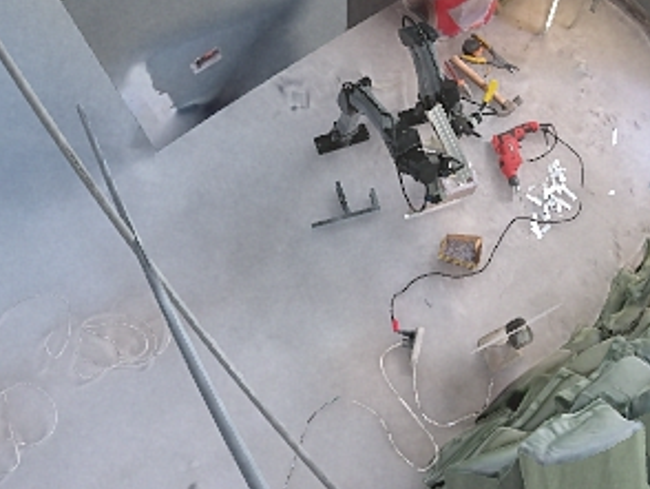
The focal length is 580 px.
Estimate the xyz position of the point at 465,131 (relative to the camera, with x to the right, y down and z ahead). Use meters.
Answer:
(0.522, -0.411, 2.060)

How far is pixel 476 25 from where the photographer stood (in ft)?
7.132

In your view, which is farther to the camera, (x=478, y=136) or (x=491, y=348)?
(x=478, y=136)

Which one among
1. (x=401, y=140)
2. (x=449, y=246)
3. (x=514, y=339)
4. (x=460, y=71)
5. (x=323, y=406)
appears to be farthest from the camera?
(x=460, y=71)

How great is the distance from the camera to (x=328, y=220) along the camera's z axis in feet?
6.393

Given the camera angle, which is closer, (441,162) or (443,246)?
(441,162)

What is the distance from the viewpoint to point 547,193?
78.95 inches

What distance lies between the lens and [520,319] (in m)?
1.633

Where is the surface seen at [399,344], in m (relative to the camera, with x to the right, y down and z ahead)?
(0.242, 0.323, 1.847)

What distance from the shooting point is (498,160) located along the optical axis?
2.012 meters

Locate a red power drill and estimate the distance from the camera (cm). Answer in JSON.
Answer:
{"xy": [514, 160], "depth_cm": 197.6}

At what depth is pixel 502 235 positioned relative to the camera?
1.965m

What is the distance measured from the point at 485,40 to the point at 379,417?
4.936 feet

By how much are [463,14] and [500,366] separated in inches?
51.30

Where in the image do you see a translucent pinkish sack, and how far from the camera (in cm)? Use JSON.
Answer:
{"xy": [452, 12], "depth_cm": 205.8}

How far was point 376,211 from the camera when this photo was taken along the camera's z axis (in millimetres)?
1966

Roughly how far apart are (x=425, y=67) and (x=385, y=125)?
0.419 metres

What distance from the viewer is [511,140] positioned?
2.008m
